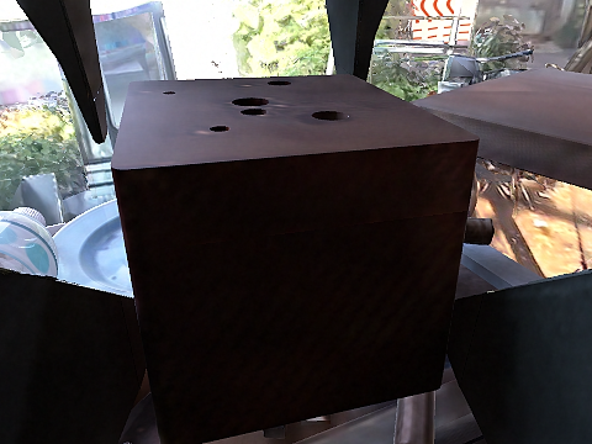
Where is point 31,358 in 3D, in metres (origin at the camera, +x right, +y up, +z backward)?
(-0.034, -0.017, -0.061)

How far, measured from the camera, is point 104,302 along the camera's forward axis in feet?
0.27

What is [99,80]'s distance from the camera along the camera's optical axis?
0.17 meters

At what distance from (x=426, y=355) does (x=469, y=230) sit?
287 mm

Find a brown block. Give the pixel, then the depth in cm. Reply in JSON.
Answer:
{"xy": [244, 238], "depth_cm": 8.2}

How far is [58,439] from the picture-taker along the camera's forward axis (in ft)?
0.22

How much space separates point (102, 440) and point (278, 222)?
0.05 m

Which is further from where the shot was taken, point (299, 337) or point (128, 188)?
point (299, 337)

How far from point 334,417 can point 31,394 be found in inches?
9.11

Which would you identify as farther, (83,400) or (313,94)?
(313,94)

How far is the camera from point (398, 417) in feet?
0.72

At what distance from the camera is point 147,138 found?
0.09 metres

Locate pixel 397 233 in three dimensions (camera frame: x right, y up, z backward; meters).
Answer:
(0.019, -0.002, -0.091)

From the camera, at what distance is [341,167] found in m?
0.08

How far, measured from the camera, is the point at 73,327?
72mm

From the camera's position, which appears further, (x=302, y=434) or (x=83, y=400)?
(x=302, y=434)

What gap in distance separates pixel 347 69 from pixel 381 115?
79mm

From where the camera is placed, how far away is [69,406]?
71 mm
